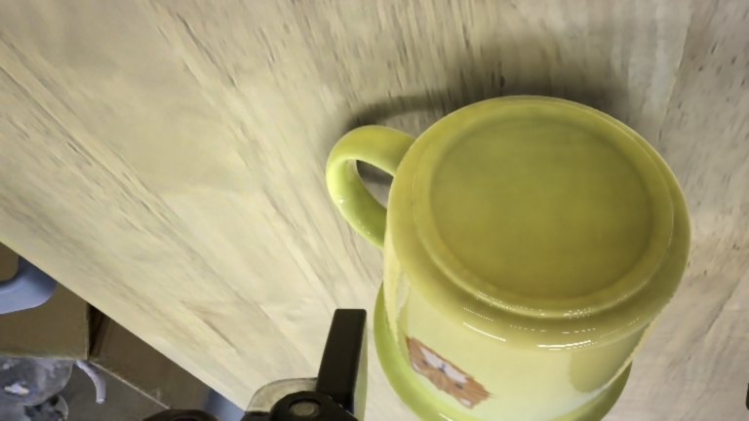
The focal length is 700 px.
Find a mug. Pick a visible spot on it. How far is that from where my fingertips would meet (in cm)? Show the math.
Where the fingertips would meet: pixel (547, 327), depth ≈ 16.9 cm
Mug: pixel (547, 244), depth ≈ 18.6 cm
Ahead = object depth - fingertip depth = 18.6 - 16.9 = 1.7 cm
Right of the fingertips ≈ 0.4 cm
Down from the fingertips ≈ -1.9 cm
Distance = √(ahead² + right² + down²) = √(1.7² + 0.4² + (-1.9)²) = 2.6 cm
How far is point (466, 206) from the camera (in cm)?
19.3
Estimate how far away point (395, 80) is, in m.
0.222
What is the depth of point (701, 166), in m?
0.243
